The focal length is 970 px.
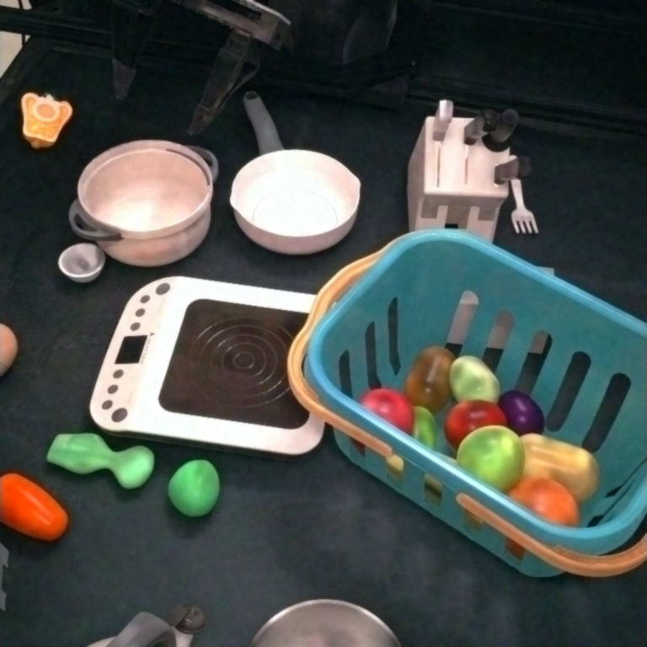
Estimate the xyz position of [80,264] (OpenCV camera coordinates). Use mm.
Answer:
(-212, -52, 844)

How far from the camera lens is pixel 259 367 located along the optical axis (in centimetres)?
74.4

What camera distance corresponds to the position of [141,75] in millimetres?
1022

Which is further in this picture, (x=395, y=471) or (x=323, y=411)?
(x=395, y=471)

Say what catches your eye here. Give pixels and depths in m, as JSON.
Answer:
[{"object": "pot", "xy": [156, 226], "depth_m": 0.878}, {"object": "white induction cooker", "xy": [215, 338], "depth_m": 0.761}, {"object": "teal basket", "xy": [419, 263], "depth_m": 0.714}, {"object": "pan", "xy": [296, 199], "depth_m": 0.904}]

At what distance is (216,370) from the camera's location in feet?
2.43

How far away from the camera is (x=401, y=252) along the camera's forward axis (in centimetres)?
69.3

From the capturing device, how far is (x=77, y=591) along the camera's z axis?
661mm

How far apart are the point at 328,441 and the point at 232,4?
59.8cm

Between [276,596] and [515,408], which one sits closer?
[276,596]

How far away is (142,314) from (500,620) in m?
0.36

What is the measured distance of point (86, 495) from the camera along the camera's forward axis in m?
0.71

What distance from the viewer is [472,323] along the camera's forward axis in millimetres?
738

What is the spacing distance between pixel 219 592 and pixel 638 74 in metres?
0.72

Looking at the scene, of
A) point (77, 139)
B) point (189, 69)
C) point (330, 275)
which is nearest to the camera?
point (330, 275)

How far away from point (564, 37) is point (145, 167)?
20.04 inches

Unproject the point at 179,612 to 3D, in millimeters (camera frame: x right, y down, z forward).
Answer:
(-87, 174, 581)

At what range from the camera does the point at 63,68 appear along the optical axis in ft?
3.37
